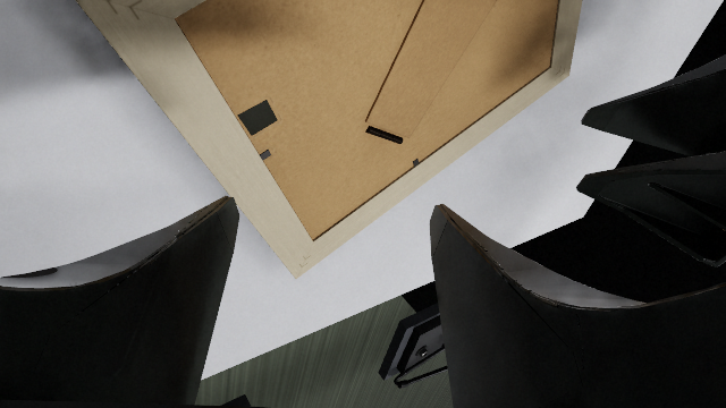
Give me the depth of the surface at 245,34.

0.173 m.

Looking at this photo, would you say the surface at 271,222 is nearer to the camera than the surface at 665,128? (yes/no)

Yes.

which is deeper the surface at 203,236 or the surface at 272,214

The surface at 272,214.

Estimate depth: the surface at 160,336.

0.098 m.

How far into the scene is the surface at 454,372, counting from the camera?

0.123 m.

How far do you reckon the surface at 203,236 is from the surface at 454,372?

0.076 m.

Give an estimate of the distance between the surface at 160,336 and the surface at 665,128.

0.313 m.

